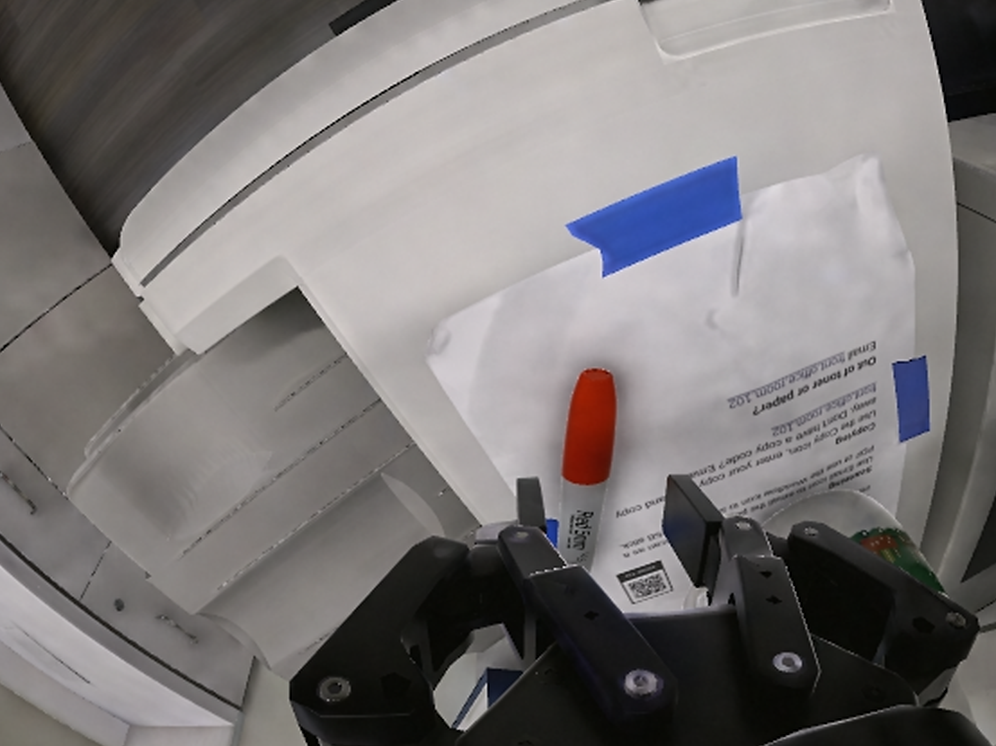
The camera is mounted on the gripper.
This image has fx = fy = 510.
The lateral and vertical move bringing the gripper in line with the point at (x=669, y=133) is 0.023 m to the right and 0.125 m up.
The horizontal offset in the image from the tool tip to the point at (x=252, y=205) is 0.124 m to the left.
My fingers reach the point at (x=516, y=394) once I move 0.027 m to the left, 0.024 m up and 0.051 m forward.
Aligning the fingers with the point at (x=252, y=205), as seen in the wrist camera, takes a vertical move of 0.105 m up.
